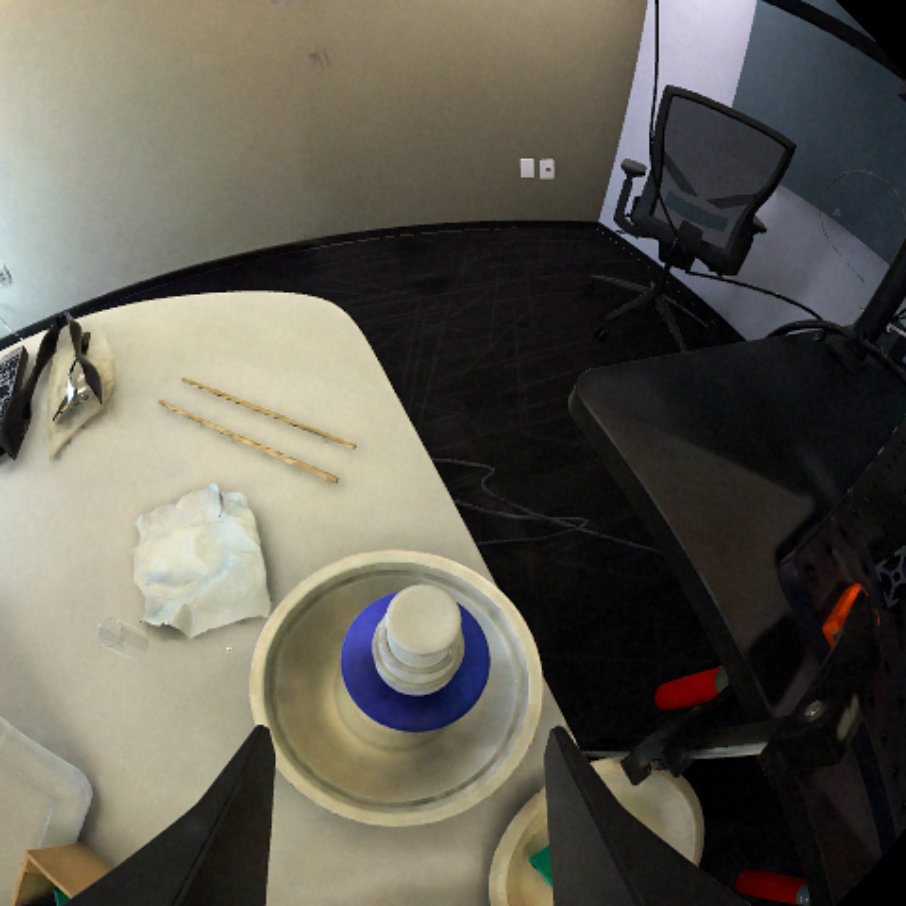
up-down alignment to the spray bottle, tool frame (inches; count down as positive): -1.0
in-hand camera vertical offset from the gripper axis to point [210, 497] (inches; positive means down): -0.2
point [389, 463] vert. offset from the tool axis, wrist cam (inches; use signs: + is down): -1.0
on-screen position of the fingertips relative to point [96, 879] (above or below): above
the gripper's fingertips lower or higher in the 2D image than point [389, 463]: lower
